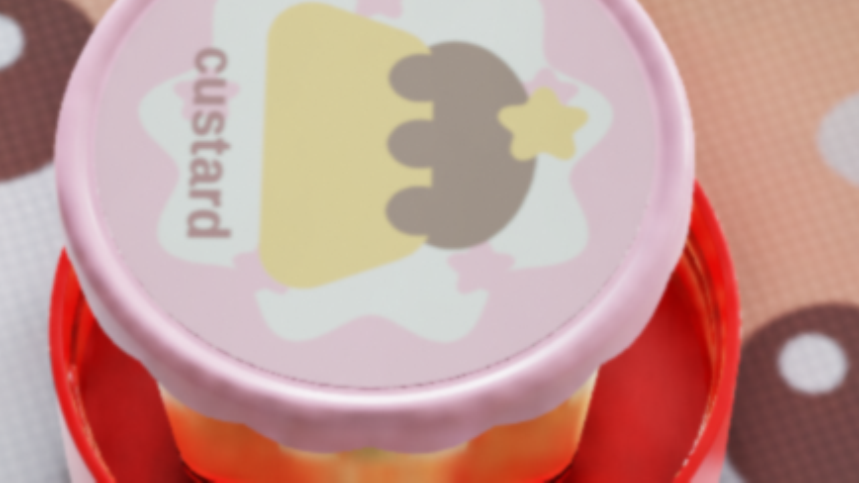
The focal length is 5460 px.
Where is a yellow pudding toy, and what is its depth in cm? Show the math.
Location: (353, 238)
Edge pixels: (55, 184), (692, 184)
Span in the image = 692 − 55 = 637 px
Actual span ≈ 5.6 cm
Distance = focal length × actual span ÷ span in the image = 5460 × 5.6 ÷ 637 = 48.0 cm
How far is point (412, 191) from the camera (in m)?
0.485
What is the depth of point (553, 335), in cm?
47.7
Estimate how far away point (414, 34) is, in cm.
49.4
